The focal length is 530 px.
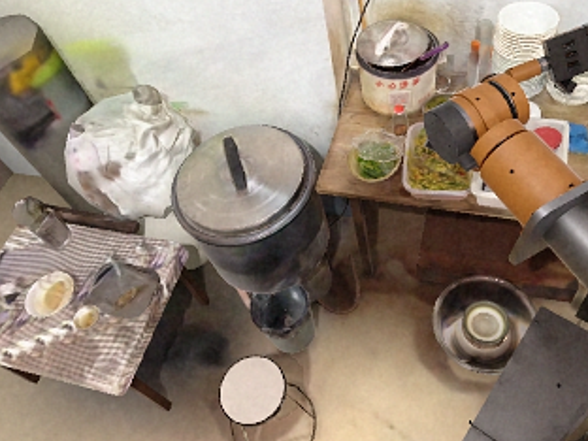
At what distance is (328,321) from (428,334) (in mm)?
418

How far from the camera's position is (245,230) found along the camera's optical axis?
173.3cm

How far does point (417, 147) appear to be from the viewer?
5.679 ft

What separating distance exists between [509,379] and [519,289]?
52.7 centimetres

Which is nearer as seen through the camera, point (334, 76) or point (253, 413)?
point (253, 413)

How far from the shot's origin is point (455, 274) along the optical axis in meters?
2.153

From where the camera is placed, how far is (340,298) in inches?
91.01

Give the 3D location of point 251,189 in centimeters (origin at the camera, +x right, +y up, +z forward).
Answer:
(-13.8, 10.4, 176.7)

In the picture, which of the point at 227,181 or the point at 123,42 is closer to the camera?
the point at 227,181

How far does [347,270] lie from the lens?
2.380 m

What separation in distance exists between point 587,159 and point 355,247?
110.0 centimetres

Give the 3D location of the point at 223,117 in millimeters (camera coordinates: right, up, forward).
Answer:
(-287, 422, 2174)

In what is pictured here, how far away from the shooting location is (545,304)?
2.108 metres

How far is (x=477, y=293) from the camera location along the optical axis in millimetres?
2152

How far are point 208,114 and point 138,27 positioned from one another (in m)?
0.437

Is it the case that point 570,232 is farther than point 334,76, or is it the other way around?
point 334,76

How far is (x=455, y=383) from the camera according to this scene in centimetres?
201.8

